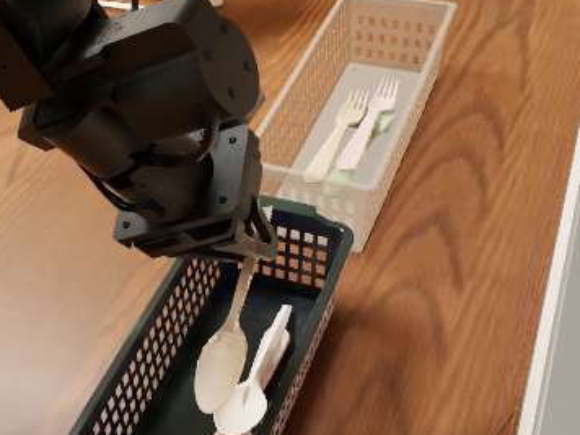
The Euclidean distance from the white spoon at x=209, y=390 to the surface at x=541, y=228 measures 0.455 metres.
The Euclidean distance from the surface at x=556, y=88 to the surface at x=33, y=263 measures 0.603 metres.
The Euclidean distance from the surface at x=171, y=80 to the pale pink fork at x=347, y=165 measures 0.504 metres.
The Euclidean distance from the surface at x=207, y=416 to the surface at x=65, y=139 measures 0.316 metres.
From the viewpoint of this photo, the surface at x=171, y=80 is 0.523 metres away.
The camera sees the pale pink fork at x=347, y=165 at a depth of 1.012 metres.
